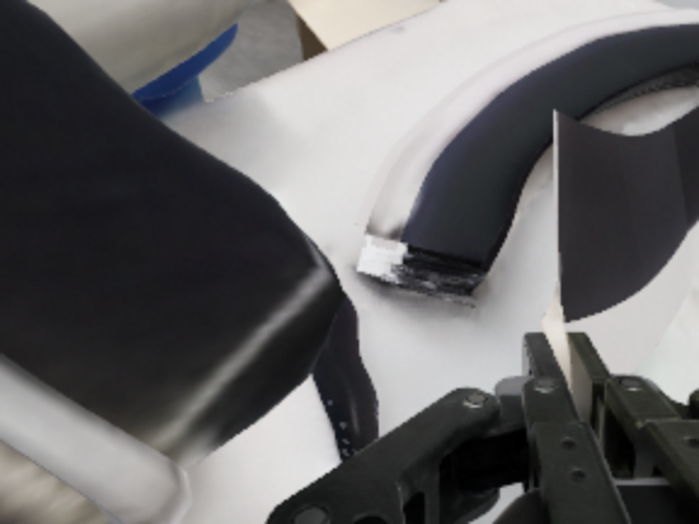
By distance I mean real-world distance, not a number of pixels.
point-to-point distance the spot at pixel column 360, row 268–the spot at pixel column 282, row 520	0.318 meters
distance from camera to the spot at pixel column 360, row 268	0.398 meters
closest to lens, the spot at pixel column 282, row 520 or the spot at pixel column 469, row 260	the spot at pixel column 282, row 520
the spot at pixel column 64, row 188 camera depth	0.098 meters
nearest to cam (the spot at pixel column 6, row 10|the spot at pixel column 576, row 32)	the spot at pixel column 6, row 10
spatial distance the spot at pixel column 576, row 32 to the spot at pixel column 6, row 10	0.587 meters
